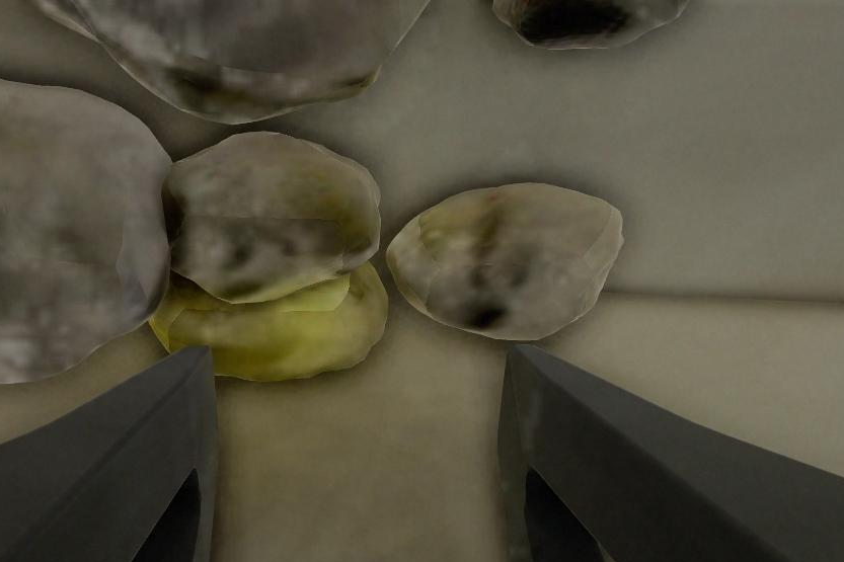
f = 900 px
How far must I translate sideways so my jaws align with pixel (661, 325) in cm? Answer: right 4.2 centimeters
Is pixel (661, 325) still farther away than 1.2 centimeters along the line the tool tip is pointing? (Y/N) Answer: Y
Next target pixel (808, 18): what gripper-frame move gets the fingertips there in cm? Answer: right 4.4 centimeters, up 3.9 centimeters and forward 0.8 centimeters
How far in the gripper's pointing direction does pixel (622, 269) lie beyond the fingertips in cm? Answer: 2.5 centimeters
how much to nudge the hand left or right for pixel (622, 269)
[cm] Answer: right 3.6 centimeters
